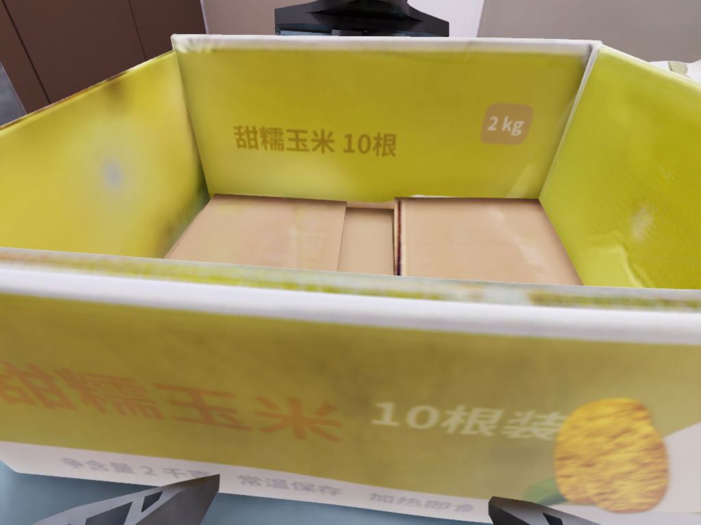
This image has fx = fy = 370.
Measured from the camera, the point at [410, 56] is 26.2 centimetres away.
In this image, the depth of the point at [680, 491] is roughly 11.9 centimetres.
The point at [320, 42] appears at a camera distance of 26.1 centimetres.
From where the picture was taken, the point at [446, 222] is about 29.6 centimetres away.
